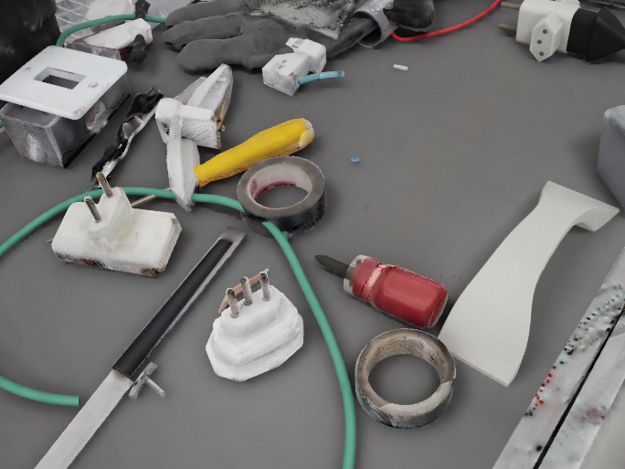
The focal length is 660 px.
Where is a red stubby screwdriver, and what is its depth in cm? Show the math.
Location: (414, 299)
Endpoints: (315, 257), (442, 311)
Size in the image = sqrt((442 - 315)^2 + (311 - 257)^2) = 138 px
Actual size: about 8.1 cm
Distance = focal length * actual size / size in the image = 660 * 8.1 / 138 = 38.7 cm
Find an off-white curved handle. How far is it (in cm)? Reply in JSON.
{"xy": [492, 295], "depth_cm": 34.2}
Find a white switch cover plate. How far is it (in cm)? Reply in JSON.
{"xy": [100, 68], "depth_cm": 48.6}
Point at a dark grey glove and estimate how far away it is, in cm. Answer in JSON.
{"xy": [259, 22], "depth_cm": 54.7}
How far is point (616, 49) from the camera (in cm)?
48.7
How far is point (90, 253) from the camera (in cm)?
41.3
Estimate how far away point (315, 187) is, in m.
0.421
